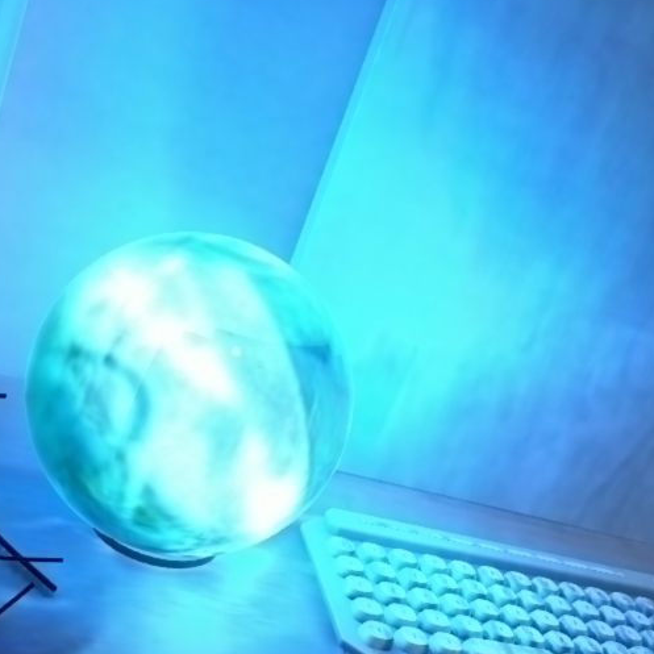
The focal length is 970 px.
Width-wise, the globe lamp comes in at 13.4 cm.
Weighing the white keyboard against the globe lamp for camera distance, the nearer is the globe lamp.
